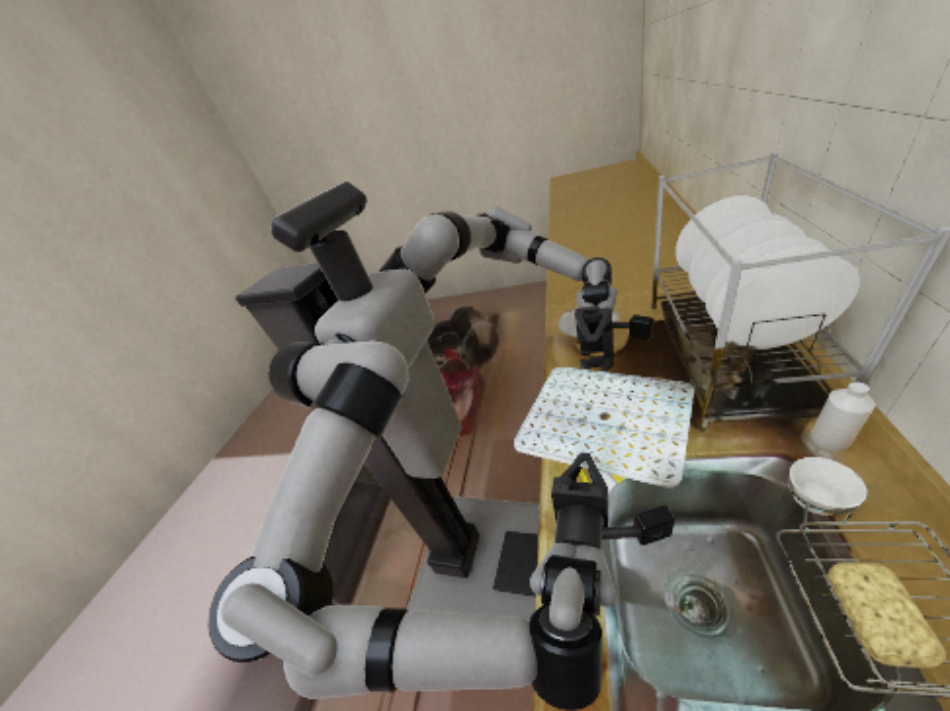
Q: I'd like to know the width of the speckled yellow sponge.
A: 6.3 cm.
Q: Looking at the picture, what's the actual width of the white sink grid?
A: 24.4 cm.
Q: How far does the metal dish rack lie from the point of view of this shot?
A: 51.0 cm.
